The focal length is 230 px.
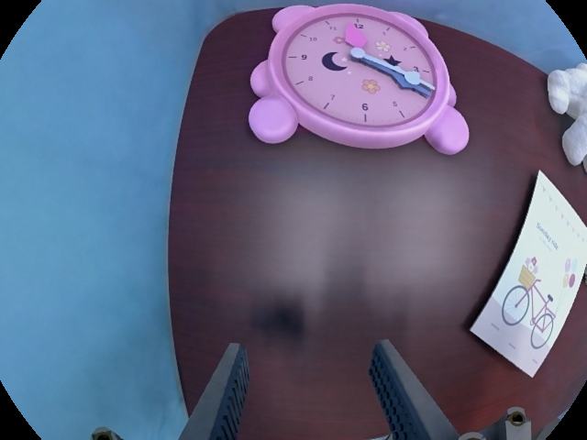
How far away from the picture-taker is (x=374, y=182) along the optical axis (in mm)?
171

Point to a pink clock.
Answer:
(369,82)

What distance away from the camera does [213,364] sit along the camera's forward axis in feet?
0.59

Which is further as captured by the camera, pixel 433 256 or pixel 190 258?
pixel 190 258

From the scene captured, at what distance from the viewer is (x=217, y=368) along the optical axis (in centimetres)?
6.9

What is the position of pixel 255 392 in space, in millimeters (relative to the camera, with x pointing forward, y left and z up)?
(174, 36, -164)

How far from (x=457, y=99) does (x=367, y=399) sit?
0.984 feet

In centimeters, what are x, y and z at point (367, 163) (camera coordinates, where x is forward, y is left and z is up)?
(17.2, -5.8, 4.5)

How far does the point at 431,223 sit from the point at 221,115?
20.5 centimetres

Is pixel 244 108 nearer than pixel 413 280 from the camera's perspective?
No

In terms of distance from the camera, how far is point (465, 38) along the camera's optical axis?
163mm

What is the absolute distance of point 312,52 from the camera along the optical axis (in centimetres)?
17.0

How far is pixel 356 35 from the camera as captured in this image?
164 millimetres

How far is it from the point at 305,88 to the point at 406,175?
0.358 ft

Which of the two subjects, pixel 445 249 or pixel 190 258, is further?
pixel 190 258

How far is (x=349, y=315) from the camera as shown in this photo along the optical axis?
0.17 m

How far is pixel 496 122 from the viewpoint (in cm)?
15.8

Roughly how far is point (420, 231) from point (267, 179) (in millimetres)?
130
